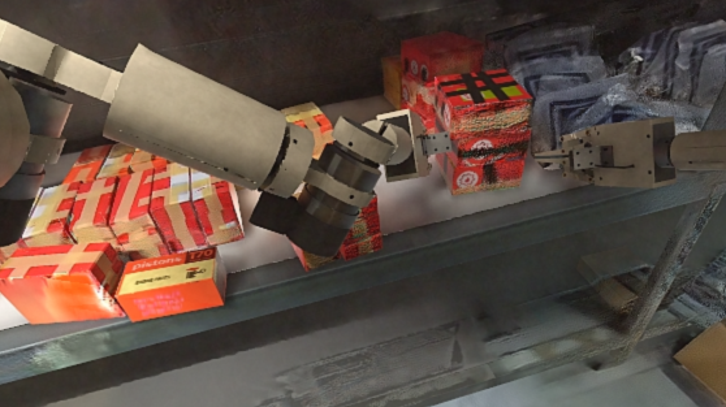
[request] What does the red box at [462, 98] measure across? [cm]
[reply] 15.6
[request] depth from camera for the red box at [462, 98]
[cm]
[reply] 61.8
